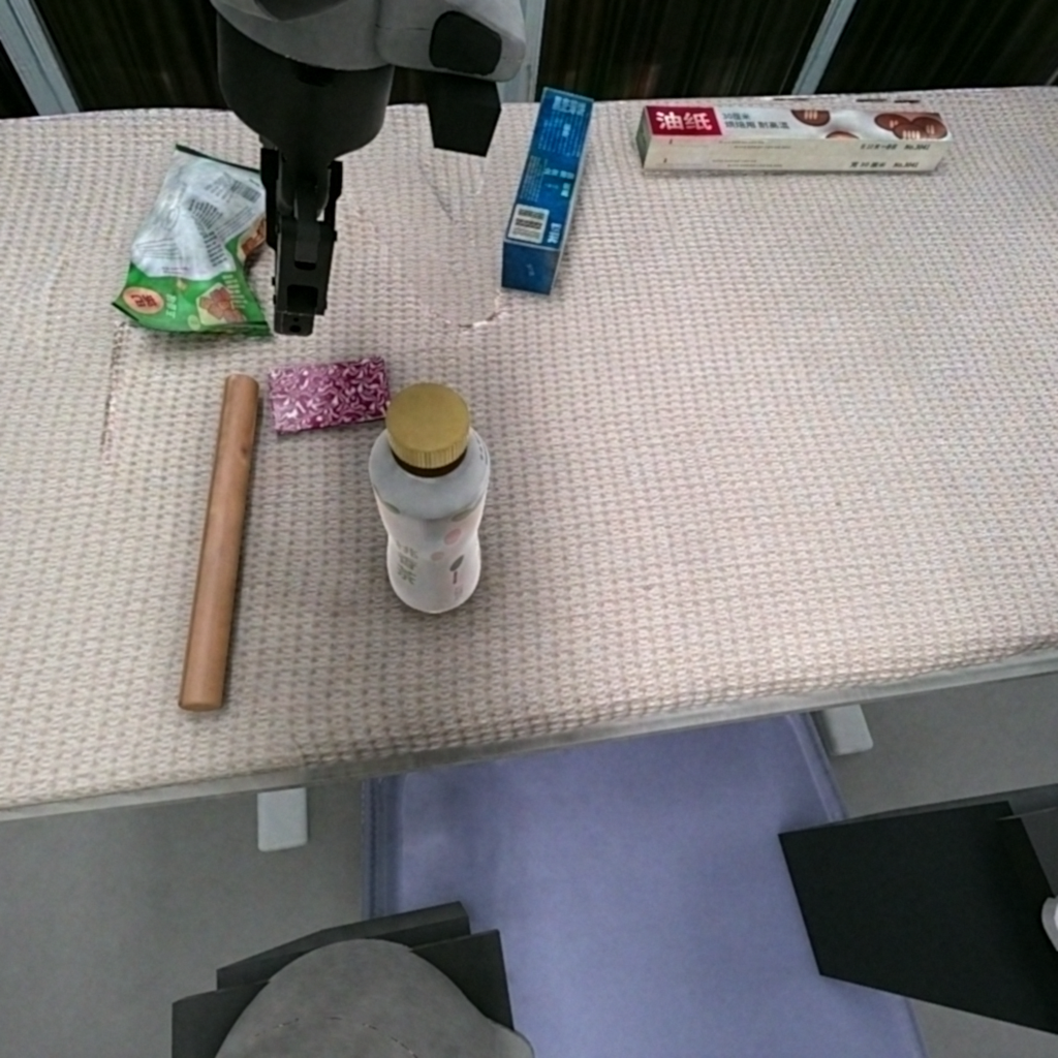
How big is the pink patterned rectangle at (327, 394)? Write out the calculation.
Real size: about 8.7 cm
Opposite edges: (269, 400), (387, 388)
Size in the image = sqrt((387 - 269)^2 + (400 - 388)^2) = 119 px
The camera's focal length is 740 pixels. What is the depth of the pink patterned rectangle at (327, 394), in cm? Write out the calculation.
Distance = focal length * real size / size in the image = 740 * 8.7 / 119 = 54.1 cm
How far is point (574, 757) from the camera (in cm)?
85.2
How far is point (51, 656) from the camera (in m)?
0.469
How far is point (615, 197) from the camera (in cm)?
69.7
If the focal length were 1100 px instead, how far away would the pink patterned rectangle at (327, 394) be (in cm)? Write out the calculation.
Distance = focal length * real size / size in the image = 1100 * 8.7 / 119 = 80.4 cm
